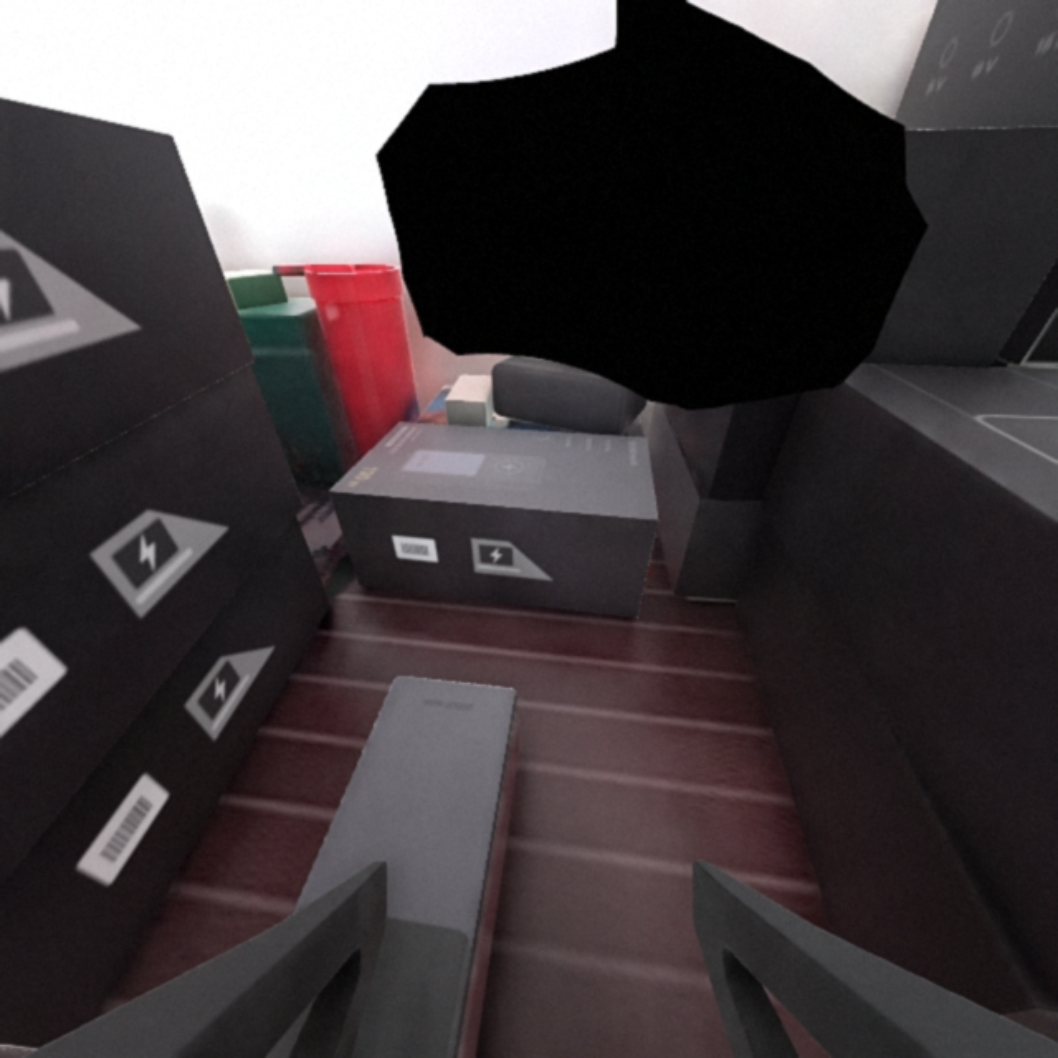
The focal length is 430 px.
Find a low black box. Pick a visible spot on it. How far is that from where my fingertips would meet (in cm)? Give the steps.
Where the fingertips would meet: at (539, 889), depth ≈ 9.5 cm
Low black box: at (462, 506), depth ≈ 23.5 cm
Ahead = object depth - fingertip depth = 23.5 - 9.5 = 14.0 cm
Right of the fingertips ≈ -3.9 cm
Down from the fingertips ≈ -9.2 cm
Total distance = sqrt(ahead^2 + right^2 + down^2) = sqrt(14.0^2 + (-3.9)^2 + (-9.2)^2) = 17.2 cm
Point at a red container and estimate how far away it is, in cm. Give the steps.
Position in the image: (369, 329)
Edges: (335, 381), (411, 361)
Apparent size = sqrt((411 - 335)^2 + (381 - 361)^2) = 79 px
Real size ≈ 6.2 cm
Depth = focal length * real size / apparent size = 430 * 6.2 / 79 = 33.7 cm
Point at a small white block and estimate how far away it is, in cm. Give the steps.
Position in the image: (475, 395)
Edges: (445, 401), (492, 401)
Apparent size = 492 - 445 = 47 px
Real size ≈ 3.5 cm
Depth = focal length * real size / apparent size = 430 * 3.5 / 47 = 32.0 cm
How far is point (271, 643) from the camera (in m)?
0.215
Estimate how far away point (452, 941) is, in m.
0.111
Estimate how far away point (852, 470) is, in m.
0.157
